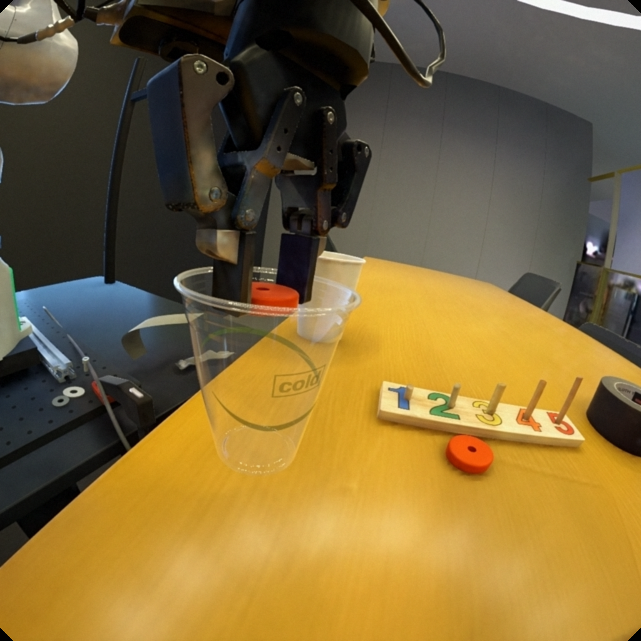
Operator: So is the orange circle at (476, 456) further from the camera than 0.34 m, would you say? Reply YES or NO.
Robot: NO
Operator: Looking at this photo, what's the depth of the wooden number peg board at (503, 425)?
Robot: 0.222 m
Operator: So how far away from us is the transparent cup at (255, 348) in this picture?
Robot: 0.120 m
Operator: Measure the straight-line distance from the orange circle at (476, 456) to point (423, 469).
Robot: 0.042 m
